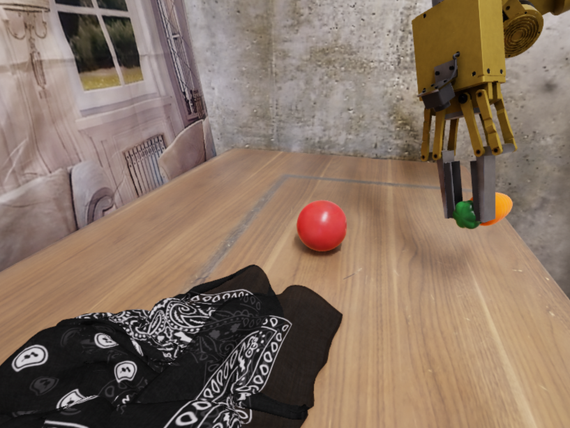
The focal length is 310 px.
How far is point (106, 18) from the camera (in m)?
0.585
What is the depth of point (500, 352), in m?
0.319
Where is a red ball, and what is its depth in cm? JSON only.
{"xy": [328, 229], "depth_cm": 44.0}
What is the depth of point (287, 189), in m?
0.715
